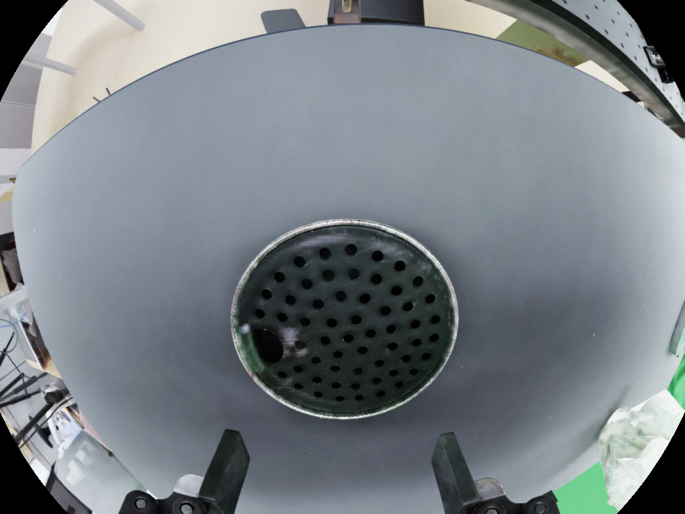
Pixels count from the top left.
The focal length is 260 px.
Could you tell me how far apart the round perforated disc at pixel column 382, row 292 and the shallow round dish at pixel column 390, row 405 really are?
=> about 5.7 centimetres
how far between pixel column 486, row 187 and pixel column 433, row 431
=> about 17.2 centimetres
What's the depth to the round perforated disc at pixel column 382, row 292?
=> about 9.0 centimetres
What distance is the shallow round dish at pixel column 390, row 405 from the camera at?
=> about 10.2 centimetres
Compute the depth of pixel column 269, row 157 in camera coordinates.
=> about 11.1 centimetres
How far does the camera sit from pixel column 433, row 431?
=> about 15.6 centimetres
How far from the camera would you say pixel column 472, row 90 is?
=> about 10.3 centimetres
